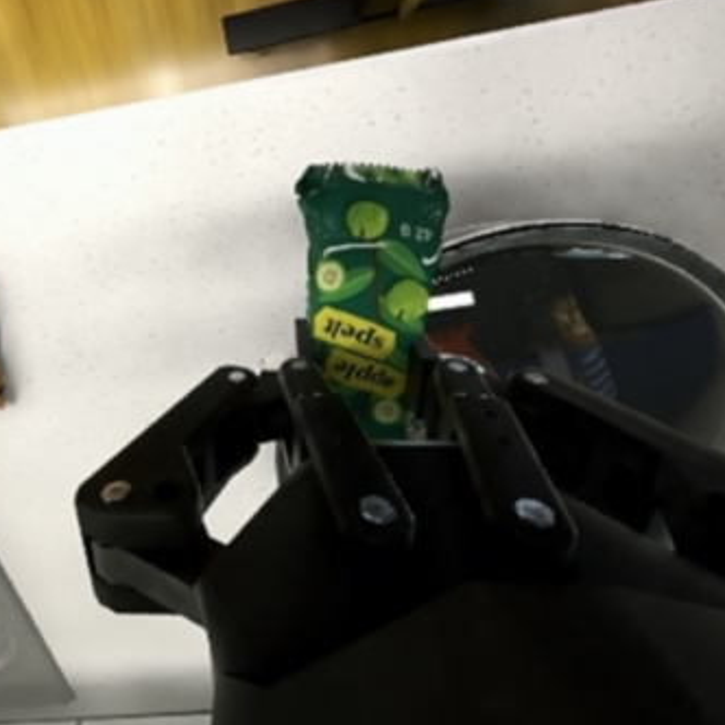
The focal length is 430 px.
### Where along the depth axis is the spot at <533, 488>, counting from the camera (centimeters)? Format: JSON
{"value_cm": 8.8}

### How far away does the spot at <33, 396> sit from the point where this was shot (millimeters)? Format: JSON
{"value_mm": 274}

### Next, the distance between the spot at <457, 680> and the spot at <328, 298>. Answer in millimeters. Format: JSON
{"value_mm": 111}

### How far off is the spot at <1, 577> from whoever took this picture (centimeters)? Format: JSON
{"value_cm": 35.8}

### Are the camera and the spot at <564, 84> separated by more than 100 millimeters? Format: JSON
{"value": true}

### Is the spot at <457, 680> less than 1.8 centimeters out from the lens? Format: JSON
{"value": false}

